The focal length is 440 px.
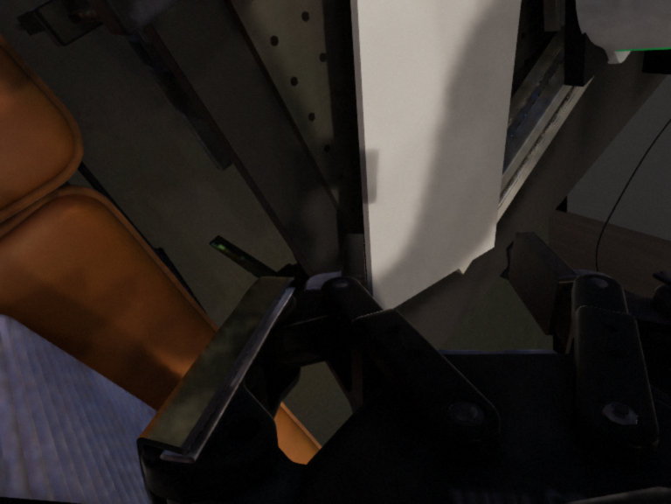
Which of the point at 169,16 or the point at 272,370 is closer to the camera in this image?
the point at 272,370

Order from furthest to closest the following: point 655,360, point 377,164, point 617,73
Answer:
point 617,73
point 377,164
point 655,360

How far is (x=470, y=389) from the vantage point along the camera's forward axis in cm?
7.9

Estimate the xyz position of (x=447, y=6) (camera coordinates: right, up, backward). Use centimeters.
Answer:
(6.8, 14.7, -26.3)

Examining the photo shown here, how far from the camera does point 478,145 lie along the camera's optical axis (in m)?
0.332

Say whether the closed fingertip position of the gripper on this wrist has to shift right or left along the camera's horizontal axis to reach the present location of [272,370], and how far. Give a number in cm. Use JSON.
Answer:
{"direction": "left", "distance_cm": 5.7}

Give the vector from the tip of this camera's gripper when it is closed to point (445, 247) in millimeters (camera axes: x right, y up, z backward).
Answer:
(49, 3, -180)

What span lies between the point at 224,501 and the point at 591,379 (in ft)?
0.230

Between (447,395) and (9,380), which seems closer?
(447,395)

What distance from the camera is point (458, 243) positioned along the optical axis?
1.189 ft

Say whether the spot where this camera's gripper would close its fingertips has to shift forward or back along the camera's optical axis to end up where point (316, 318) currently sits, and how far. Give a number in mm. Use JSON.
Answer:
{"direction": "back", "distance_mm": 52}

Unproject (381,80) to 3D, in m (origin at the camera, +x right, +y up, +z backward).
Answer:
(0.026, 0.098, -0.251)

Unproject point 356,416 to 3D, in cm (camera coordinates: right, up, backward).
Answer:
(0.4, -3.2, -8.6)

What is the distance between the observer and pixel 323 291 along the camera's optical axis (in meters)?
0.122

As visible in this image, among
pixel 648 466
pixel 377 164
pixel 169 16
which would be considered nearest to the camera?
pixel 648 466

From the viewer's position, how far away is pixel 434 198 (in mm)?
321

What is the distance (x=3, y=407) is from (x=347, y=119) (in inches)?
9.54

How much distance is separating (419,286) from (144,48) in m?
0.744

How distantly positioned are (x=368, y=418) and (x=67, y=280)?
0.247 metres

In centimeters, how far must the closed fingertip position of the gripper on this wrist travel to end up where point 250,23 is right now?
16.1

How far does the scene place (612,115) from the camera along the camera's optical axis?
598 mm

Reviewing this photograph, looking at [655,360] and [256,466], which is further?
[655,360]

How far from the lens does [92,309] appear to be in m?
0.289

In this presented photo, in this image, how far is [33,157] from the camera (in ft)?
0.747

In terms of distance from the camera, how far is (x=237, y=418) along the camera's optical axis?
81mm

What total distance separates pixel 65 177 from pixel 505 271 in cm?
49.7

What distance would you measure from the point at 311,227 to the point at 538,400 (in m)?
0.250
